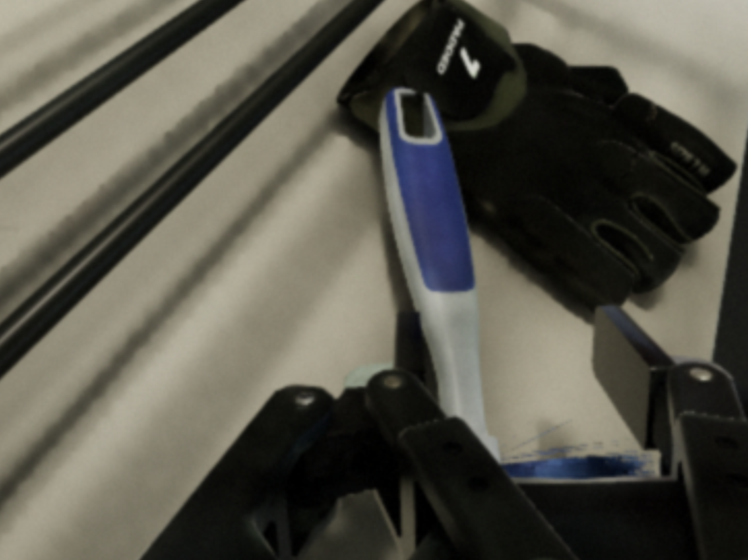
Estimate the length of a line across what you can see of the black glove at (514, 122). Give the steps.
Real span: about 17.0 cm
Opposite edges: (390, 29), (685, 251)
Apparent span = sqrt((685 - 390)^2 + (251 - 29)^2) = 369 px
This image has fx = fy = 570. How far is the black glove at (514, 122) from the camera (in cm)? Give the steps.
Distance = focal length * real span / apparent span = 570 * 17.0 / 369 = 26.3 cm
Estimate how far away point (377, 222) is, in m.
0.231
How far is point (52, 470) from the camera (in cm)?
15.7
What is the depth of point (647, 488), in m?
0.093
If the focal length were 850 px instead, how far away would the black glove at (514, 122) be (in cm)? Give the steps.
Distance = focal length * real span / apparent span = 850 * 17.0 / 369 = 39.2 cm
